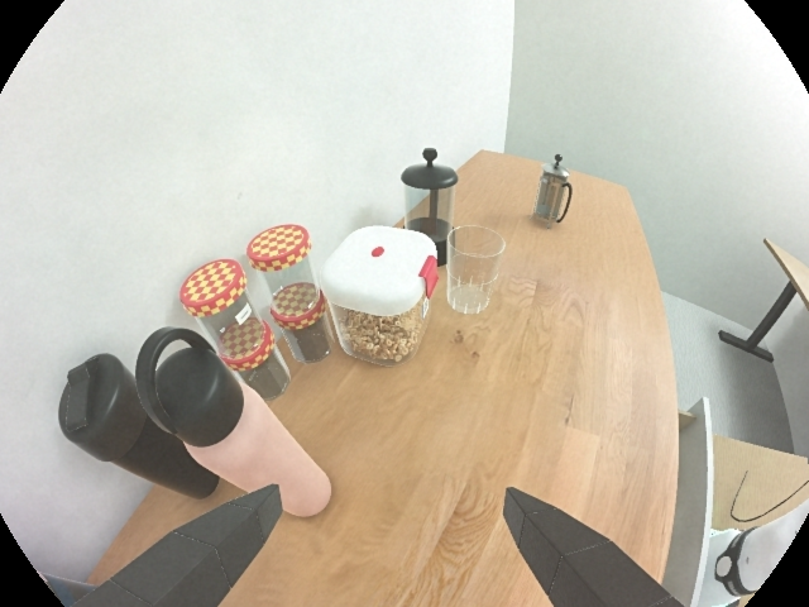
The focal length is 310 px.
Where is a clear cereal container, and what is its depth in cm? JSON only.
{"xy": [372, 271], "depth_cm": 37.6}
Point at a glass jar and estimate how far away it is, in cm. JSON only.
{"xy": [228, 324], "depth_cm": 29.0}
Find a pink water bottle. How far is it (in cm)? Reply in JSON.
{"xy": [257, 434], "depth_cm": 16.9}
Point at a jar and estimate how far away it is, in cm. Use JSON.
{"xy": [302, 343], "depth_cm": 41.2}
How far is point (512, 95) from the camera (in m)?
1.41
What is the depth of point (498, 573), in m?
0.24
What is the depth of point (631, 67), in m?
0.98
